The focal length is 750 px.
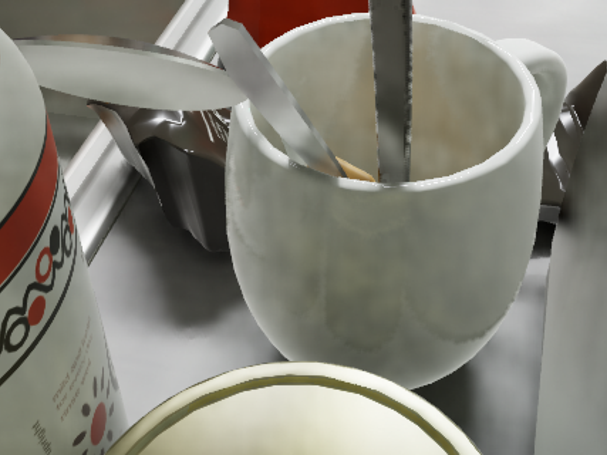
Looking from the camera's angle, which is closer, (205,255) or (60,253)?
(60,253)

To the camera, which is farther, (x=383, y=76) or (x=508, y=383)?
(x=508, y=383)

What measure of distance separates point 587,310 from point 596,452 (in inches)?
1.86

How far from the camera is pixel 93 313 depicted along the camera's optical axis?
0.158 meters

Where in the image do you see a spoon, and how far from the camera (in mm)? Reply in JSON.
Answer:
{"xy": [203, 90], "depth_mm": 186}

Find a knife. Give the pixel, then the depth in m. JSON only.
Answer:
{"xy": [280, 110], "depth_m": 0.154}

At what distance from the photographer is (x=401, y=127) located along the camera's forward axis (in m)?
0.158

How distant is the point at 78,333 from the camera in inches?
5.76

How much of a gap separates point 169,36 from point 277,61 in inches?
9.45

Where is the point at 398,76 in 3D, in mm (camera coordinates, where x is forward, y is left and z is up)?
(138, -18, 28)

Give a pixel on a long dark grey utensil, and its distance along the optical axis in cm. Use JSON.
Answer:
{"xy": [395, 54], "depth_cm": 13.2}

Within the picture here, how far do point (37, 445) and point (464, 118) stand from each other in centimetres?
17.2

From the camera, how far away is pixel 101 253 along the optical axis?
32.3 centimetres

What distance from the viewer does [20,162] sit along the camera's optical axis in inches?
4.49

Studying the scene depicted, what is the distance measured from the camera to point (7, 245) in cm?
11.3

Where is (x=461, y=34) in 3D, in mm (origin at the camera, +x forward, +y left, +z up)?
(229, -48, 59)

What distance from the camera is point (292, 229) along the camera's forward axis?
19.3 cm

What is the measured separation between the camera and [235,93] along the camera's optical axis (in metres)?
0.183

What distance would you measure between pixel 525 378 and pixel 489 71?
0.114 metres

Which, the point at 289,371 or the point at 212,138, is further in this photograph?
the point at 212,138
